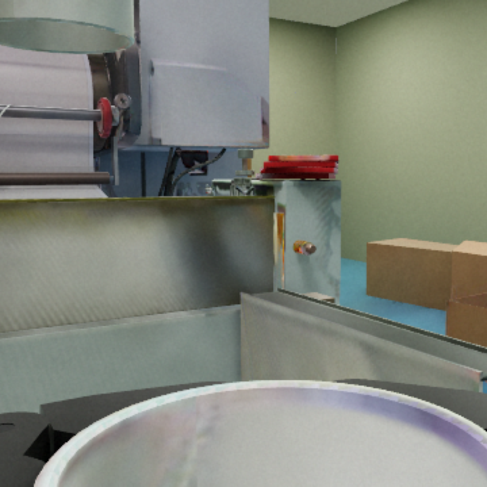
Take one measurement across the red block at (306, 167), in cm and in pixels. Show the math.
Physical size ≈ 7.8 cm
Edge pixels: (263, 167), (338, 167)
Size in pixels = 338 - 263 = 75 px
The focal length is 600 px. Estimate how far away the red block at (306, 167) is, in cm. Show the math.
Depth = focal length × physical size / size in pixels = 600 × 7.8 / 75 = 62.4 cm
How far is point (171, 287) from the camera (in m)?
0.586
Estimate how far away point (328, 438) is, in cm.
15.1
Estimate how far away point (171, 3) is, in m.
1.338
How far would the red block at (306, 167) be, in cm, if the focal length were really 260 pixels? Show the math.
Depth = focal length × physical size / size in pixels = 260 × 7.8 / 75 = 27.0 cm
